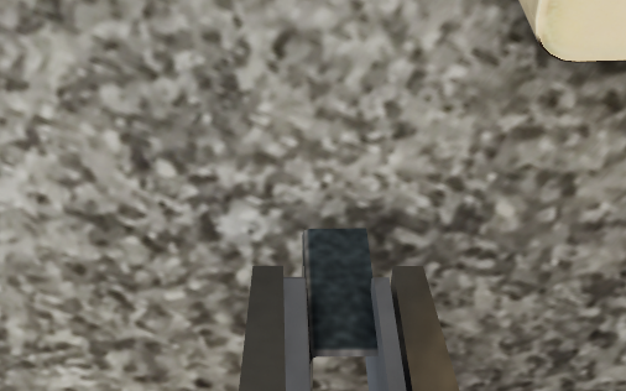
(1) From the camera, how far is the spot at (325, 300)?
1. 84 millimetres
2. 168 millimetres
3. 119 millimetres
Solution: 3.
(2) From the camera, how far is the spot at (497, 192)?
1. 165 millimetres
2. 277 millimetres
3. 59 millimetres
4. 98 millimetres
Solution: 1.
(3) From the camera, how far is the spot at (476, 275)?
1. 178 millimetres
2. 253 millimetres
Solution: 1.
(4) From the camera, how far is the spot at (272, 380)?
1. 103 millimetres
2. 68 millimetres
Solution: 1.
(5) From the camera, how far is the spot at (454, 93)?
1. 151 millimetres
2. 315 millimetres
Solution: 1.
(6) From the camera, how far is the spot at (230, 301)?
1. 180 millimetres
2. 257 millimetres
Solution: 1.
